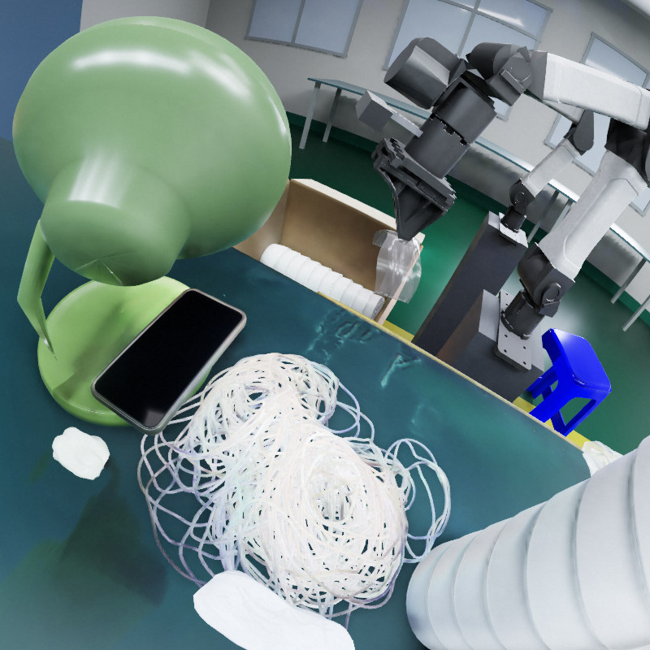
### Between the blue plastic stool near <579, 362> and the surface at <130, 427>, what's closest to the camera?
The surface at <130, 427>

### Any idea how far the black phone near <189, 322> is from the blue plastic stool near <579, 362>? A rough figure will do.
1.34 m

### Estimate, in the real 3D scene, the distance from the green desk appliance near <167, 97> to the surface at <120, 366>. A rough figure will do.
0.25 m

